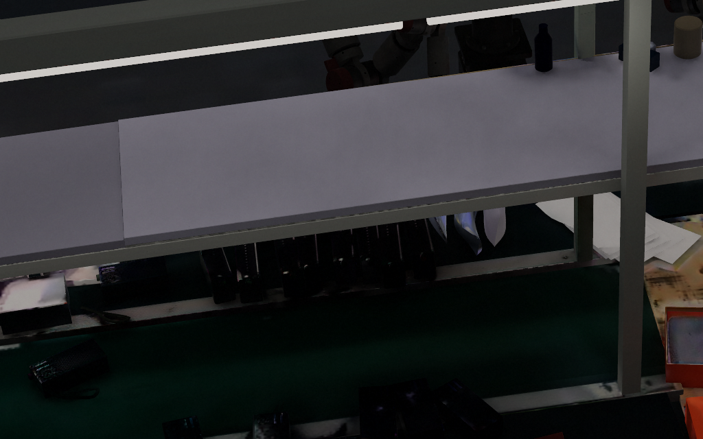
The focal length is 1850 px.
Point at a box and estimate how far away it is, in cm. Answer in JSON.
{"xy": [29, 305], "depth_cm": 397.6}
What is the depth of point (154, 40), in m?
2.836
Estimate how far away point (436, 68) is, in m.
4.169
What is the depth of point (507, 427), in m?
3.660
